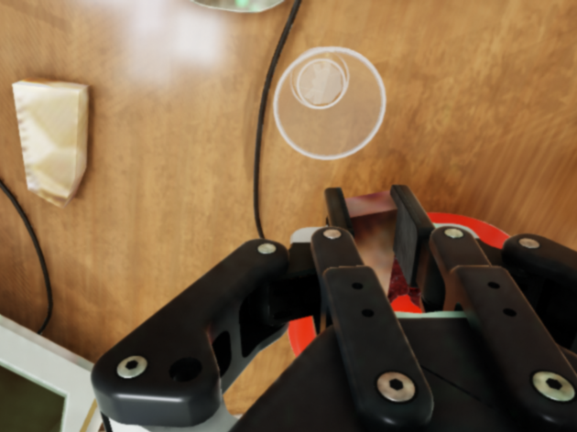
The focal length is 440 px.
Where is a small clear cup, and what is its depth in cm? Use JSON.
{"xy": [323, 113], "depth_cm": 22.6}
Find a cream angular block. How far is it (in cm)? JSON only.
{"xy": [49, 135], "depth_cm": 23.3}
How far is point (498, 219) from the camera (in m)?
0.279
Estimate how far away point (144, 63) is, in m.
0.233
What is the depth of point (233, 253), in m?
0.115
